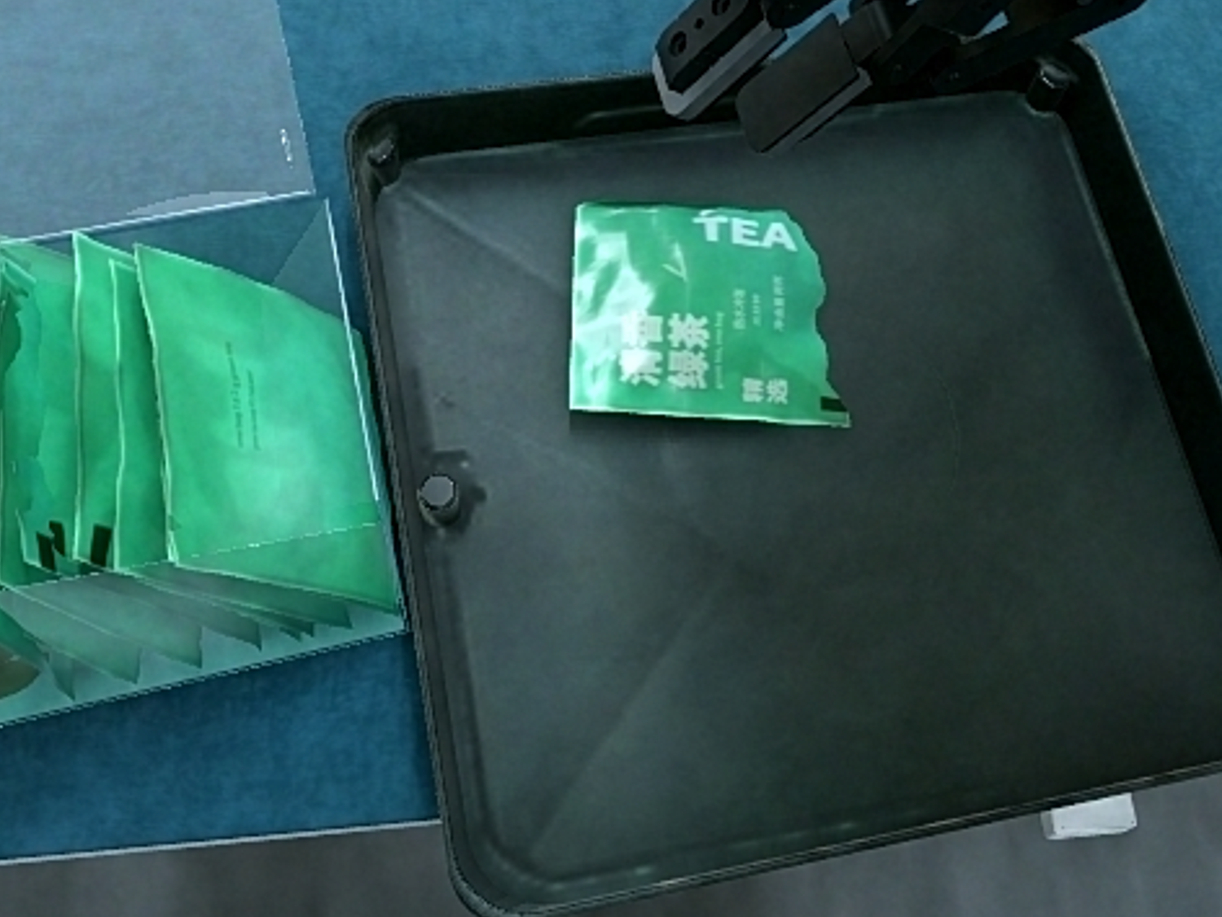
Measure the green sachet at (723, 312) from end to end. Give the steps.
Physical size ≈ 8.7 cm
Edges: (572, 305), (815, 317)
Size in the image = √((815 − 572)² + (317 − 305)²) = 243 px
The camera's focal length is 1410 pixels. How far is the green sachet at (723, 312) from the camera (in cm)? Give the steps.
Distance from the camera = focal length × physical size / size in the image = 1410 × 8.7 / 243 = 50.5 cm
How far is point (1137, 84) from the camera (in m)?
0.56
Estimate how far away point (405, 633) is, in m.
0.44
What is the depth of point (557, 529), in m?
0.46
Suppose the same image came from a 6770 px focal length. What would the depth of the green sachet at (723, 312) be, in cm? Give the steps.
Distance from the camera = focal length × physical size / size in the image = 6770 × 8.7 / 243 = 242.4 cm
